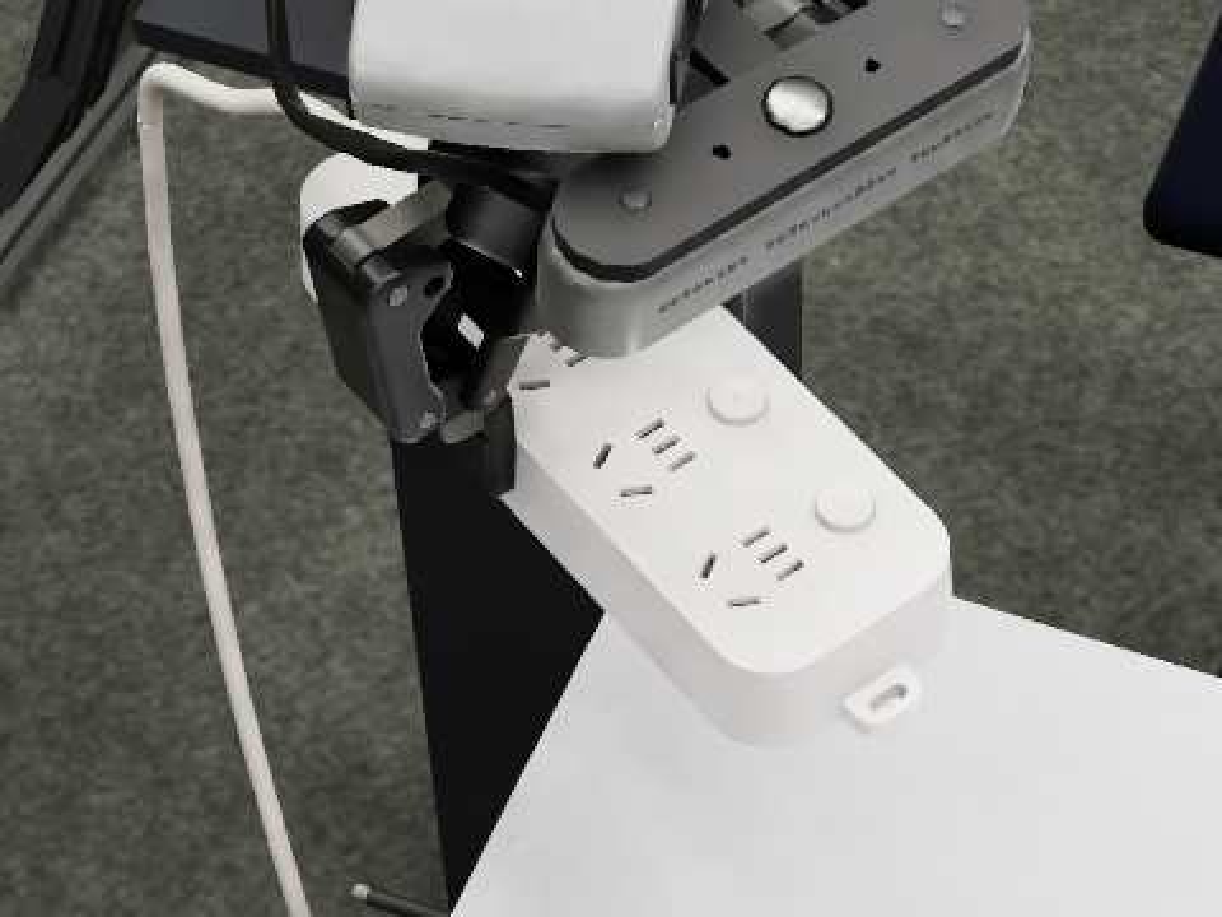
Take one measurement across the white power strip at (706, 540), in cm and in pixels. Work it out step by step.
Real size ≈ 7.4 cm
Opposite edges: (621, 626), (832, 415)
Apparent size = √((832 - 621)² + (626 - 415)²) = 298 px
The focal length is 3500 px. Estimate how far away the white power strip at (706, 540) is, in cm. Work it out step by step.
Distance from the camera = focal length × real size / apparent size = 3500 × 7.4 / 298 = 86.9 cm
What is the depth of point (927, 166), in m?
0.75
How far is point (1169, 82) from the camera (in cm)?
215.9
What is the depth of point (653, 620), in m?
0.84
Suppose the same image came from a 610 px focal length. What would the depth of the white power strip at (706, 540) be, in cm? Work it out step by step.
Distance from the camera = focal length × real size / apparent size = 610 × 7.4 / 298 = 15.1 cm
